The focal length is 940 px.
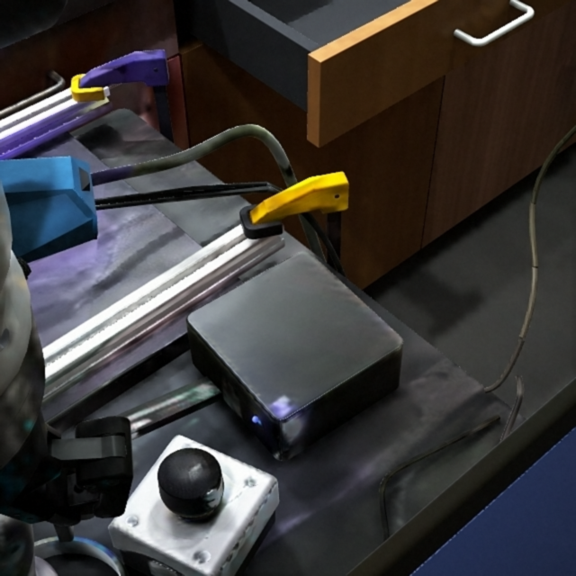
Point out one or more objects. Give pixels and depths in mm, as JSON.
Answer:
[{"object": "small computer", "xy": [290, 360], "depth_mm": 650}]

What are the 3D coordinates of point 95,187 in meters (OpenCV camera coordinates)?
(-0.168, -0.088, 0.822)

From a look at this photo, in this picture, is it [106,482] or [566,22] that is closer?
[106,482]

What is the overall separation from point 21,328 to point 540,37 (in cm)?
157.9

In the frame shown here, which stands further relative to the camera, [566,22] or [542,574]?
[566,22]

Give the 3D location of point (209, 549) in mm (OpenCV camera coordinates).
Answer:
(-46, 153, 549)

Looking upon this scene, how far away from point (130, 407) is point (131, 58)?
1.097ft

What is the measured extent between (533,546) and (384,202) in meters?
1.384

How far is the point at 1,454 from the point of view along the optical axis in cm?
29.6

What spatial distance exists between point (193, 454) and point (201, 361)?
0.486ft

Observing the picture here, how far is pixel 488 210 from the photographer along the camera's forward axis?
6.679ft

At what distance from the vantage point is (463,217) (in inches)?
74.40

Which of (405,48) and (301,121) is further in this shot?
(301,121)

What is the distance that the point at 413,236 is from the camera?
178.6 centimetres

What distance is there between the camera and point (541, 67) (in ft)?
5.752

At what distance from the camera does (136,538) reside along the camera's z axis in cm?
55.5

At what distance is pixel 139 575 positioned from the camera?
1.975ft

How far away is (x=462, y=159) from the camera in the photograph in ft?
5.726
